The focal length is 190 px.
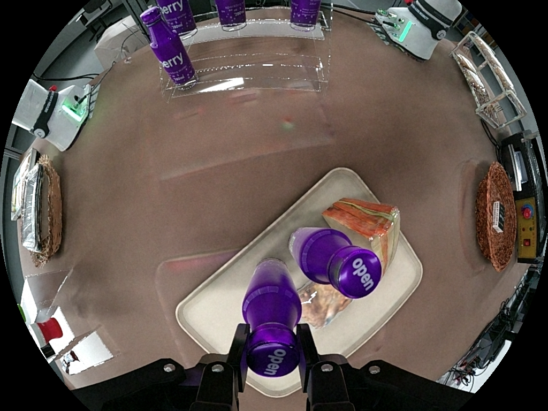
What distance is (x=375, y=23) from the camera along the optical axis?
29.3 centimetres

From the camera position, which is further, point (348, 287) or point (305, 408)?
point (305, 408)

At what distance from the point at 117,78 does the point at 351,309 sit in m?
0.776

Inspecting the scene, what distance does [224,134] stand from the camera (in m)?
0.295

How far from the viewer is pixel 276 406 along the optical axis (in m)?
0.238

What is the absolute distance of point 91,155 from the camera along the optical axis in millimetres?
292

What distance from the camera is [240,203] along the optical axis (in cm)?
28.3

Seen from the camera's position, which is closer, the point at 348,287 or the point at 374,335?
the point at 348,287

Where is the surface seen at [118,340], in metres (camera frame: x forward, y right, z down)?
(0.248, -0.355, 0.307)

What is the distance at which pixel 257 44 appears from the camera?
0.321 m

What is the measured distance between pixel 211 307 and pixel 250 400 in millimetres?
243

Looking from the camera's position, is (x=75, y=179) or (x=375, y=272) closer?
(x=375, y=272)

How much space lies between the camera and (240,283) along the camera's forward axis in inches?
10.48

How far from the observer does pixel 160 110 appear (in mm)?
301

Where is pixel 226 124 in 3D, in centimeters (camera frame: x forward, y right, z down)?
(29.6, -8.1, -13.7)

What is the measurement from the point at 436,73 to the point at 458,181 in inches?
14.38

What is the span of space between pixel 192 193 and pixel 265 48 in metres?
0.349
